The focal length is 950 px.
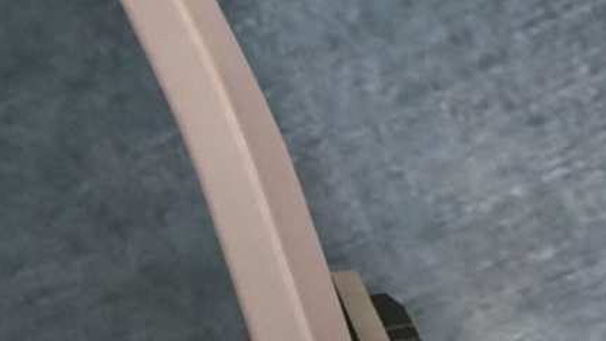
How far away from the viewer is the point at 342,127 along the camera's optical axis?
0.656ft

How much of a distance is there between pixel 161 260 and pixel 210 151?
0.243 feet

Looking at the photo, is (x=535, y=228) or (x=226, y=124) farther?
(x=535, y=228)

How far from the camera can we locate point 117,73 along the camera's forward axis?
0.20 m

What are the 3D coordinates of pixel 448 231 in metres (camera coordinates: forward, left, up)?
(0.202, -0.031, -0.013)

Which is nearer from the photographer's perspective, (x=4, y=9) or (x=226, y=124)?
(x=226, y=124)

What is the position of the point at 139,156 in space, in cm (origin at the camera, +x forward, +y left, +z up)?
(20.2, 3.5, 0.3)

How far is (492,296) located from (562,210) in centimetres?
2.4

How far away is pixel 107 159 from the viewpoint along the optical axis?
20.2 centimetres

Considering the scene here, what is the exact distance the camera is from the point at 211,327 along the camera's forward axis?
0.21 metres

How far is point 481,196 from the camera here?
7.91 inches

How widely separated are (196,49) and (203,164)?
17 mm

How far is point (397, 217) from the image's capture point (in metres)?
0.20

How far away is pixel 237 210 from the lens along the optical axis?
13.4 centimetres

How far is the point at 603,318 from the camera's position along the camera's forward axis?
0.667 feet

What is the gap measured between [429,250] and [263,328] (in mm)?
78

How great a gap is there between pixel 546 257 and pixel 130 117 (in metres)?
0.09

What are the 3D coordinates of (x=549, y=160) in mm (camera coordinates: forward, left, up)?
(200, -52, 2)

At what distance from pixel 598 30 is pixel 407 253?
0.06 metres

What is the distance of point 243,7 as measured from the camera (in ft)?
0.65
